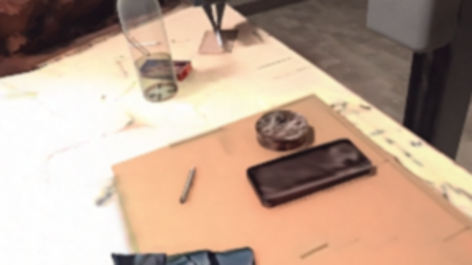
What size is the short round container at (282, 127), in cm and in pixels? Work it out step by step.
Actual span: about 8.1 cm
Edges: (254, 130), (307, 130)
Apparent span = 307 - 254 = 53 px
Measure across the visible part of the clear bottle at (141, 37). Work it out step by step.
Actual span: about 7.5 cm
Edges: (126, 43), (166, 29)
Apparent span = sqrt((166 - 126)^2 + (43 - 29)^2) = 42 px
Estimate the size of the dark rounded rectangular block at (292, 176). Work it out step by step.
Actual span: about 16.9 cm
Edges: (253, 190), (363, 153)
Apparent span = sqrt((363 - 253)^2 + (190 - 153)^2) = 116 px
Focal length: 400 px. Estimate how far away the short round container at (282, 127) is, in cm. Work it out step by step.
Distance = focal length * actual span / apparent span = 400 * 8.1 / 53 = 61.1 cm
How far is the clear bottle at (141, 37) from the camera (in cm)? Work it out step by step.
Distance = focal length * actual span / apparent span = 400 * 7.5 / 42 = 71.4 cm
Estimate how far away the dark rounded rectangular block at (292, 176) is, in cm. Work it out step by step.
Distance = focal length * actual span / apparent span = 400 * 16.9 / 116 = 58.3 cm
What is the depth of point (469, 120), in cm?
210.0
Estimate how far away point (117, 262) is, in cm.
48.4
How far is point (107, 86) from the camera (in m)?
0.873
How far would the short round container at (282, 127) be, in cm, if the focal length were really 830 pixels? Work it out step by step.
Distance = focal length * actual span / apparent span = 830 * 8.1 / 53 = 126.8 cm
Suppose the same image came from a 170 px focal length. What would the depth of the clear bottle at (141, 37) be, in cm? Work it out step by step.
Distance = focal length * actual span / apparent span = 170 * 7.5 / 42 = 30.4 cm
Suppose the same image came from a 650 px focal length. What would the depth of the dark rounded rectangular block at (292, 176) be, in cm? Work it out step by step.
Distance = focal length * actual span / apparent span = 650 * 16.9 / 116 = 94.7 cm
